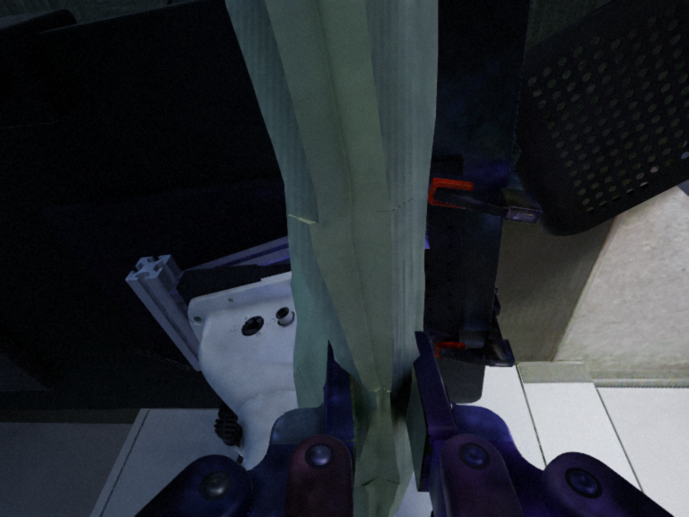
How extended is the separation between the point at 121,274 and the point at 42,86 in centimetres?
22.8

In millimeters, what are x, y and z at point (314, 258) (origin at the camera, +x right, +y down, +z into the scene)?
(-6, 0, 72)

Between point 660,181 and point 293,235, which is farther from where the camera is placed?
point 660,181

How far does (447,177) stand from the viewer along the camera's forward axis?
1.152 feet

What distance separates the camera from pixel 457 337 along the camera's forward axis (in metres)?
0.505

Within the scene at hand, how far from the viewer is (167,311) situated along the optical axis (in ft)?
1.530

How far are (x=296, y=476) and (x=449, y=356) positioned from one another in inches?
18.55

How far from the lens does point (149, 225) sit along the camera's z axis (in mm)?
416

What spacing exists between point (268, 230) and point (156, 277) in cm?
13.4

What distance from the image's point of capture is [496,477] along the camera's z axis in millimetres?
70

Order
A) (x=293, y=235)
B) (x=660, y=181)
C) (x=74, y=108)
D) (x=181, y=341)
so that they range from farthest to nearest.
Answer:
(x=660, y=181) → (x=181, y=341) → (x=74, y=108) → (x=293, y=235)

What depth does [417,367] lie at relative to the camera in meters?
0.099

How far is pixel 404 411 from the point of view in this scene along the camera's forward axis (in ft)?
0.356

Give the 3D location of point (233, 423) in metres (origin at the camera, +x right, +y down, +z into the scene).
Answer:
(-0.092, 0.137, 0.315)

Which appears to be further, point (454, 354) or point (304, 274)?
point (454, 354)

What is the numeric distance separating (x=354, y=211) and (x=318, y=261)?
12mm

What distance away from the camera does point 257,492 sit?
0.074m
